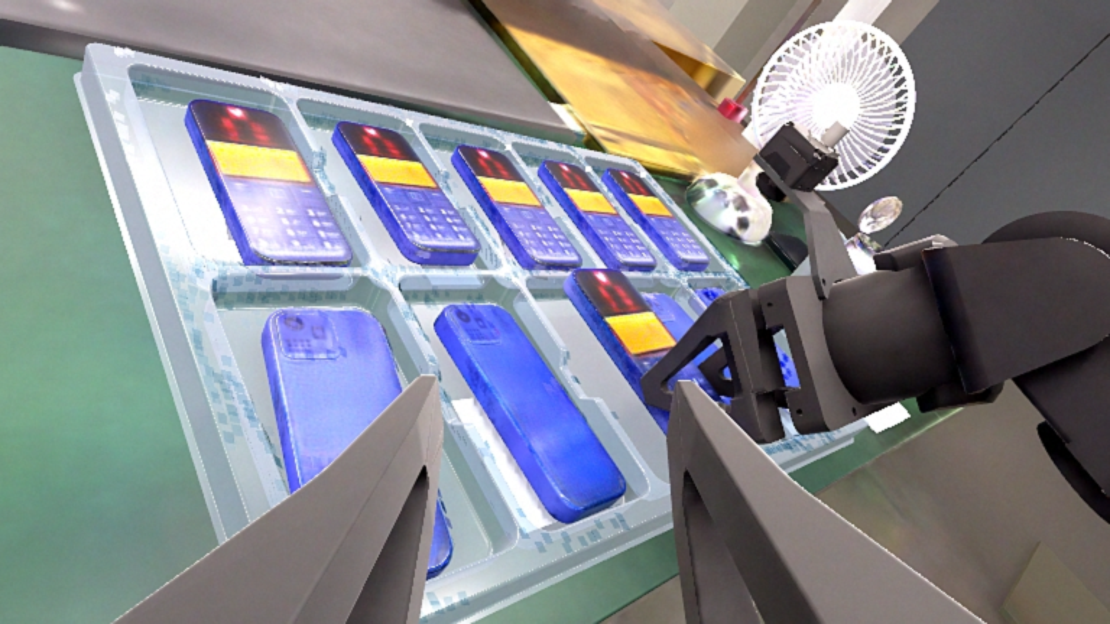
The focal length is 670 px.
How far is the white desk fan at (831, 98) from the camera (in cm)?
69.1
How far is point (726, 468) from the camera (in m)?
0.08
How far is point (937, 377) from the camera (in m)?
0.26
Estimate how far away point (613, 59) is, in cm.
94.7
